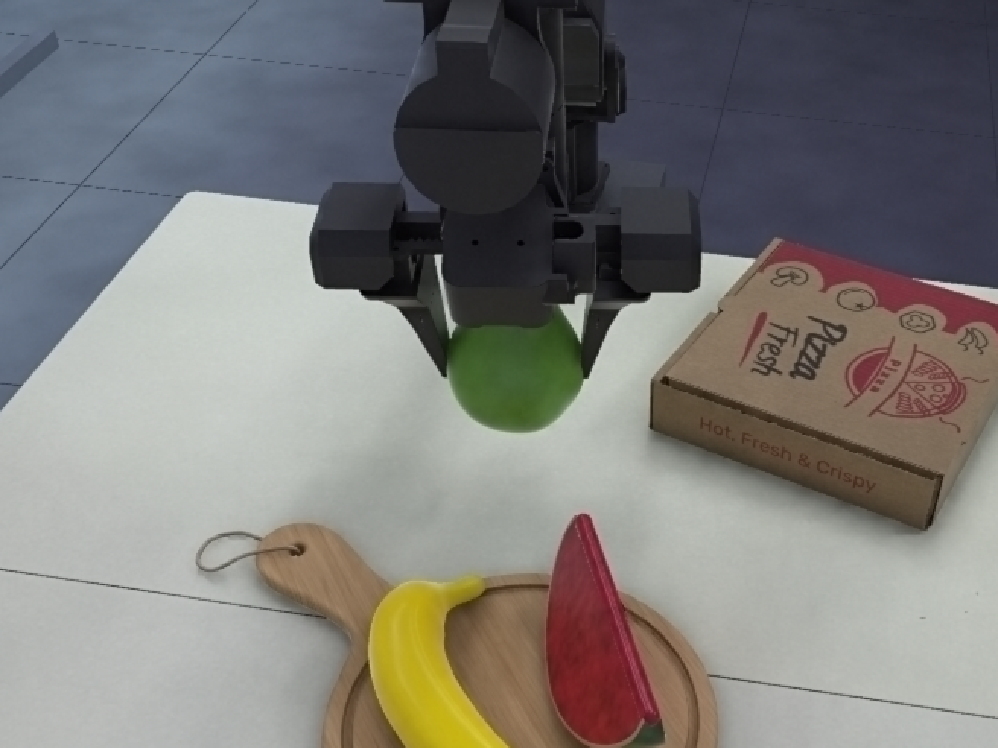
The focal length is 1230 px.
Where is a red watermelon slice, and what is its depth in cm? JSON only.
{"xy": [604, 710], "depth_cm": 54.6}
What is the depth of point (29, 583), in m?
0.656
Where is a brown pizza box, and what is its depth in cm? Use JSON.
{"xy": [901, 354], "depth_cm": 75.4}
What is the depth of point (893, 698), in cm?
62.4
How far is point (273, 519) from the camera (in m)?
0.696
